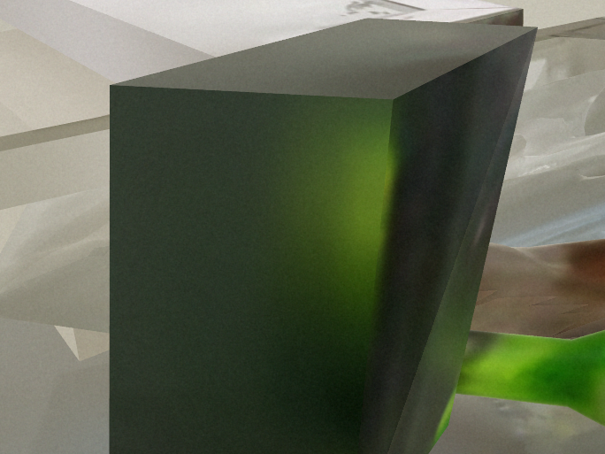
In terms of distance to the camera, between the surface at column 179, row 403 and the surface at column 331, row 272 the larger belongs to the surface at column 179, row 403.
The vector from the tall dark box seen at column 225, row 306 to the surface at column 179, row 403 has a length of 2.8 centimeters.
As for the surface at column 416, row 130 and the surface at column 264, row 47, the farther away is the surface at column 264, row 47.
In camera coordinates, the tall dark box seen at column 225, row 306 has a depth of 17.7 centimeters.
